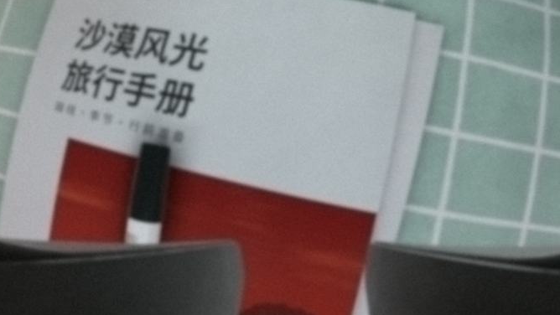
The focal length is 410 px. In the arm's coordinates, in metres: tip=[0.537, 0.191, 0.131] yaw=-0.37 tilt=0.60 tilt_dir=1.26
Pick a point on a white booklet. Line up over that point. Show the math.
White booklet: at (416, 111)
Spot straight below the gripper: (316, 214)
Error right in the picture: about 0.047 m
Error up in the picture: about 0.047 m
Picture right, in the arm's axes = (cos(yaw), sin(yaw)) = (cos(-0.37), sin(-0.37)) = (0.932, -0.362)
Picture up, in the arm's axes = (-sin(yaw), cos(yaw)) = (0.362, 0.932)
Move = error right * picture right + error up * picture up = 0.047 * (0.932, -0.362) + 0.047 * (0.362, 0.932) = (0.061, 0.027) m
New position = tip + move = (0.537, 0.191) + (0.061, 0.027) = (0.598, 0.218) m
Distance to move = sqrt(0.061^2 + 0.027^2) = 0.067 m
Lined up to begin with (within 0.02 m)? 0.067 >= 0.02, so no
